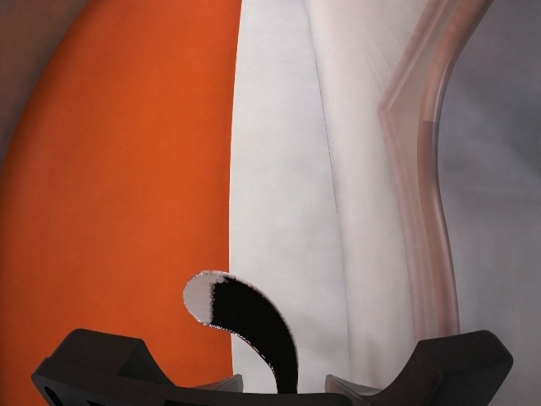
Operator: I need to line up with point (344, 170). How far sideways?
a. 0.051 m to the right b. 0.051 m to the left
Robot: a
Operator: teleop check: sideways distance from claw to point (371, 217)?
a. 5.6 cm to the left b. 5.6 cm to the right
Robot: b
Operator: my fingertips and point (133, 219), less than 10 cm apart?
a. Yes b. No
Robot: b
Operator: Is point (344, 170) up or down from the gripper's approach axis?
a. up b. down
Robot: a
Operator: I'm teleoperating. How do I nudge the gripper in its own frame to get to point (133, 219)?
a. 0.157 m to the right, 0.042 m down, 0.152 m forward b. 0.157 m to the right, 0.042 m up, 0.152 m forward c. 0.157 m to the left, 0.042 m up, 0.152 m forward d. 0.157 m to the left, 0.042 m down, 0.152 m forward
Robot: c
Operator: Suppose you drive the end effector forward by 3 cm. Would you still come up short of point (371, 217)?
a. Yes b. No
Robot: a
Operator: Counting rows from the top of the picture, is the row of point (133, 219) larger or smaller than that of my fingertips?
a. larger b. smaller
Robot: b
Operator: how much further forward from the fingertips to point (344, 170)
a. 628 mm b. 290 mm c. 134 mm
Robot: c
